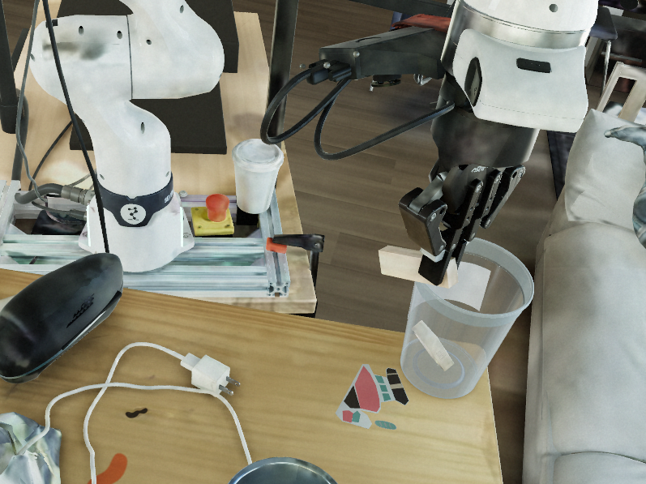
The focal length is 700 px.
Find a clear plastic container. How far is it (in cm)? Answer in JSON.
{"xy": [447, 370], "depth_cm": 69.0}
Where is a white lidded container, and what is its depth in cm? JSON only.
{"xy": [257, 170], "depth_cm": 119.9}
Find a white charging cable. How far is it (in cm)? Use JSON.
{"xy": [193, 359], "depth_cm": 69.8}
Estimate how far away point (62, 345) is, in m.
0.669
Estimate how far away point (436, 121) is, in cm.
50.3
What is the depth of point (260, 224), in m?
1.267
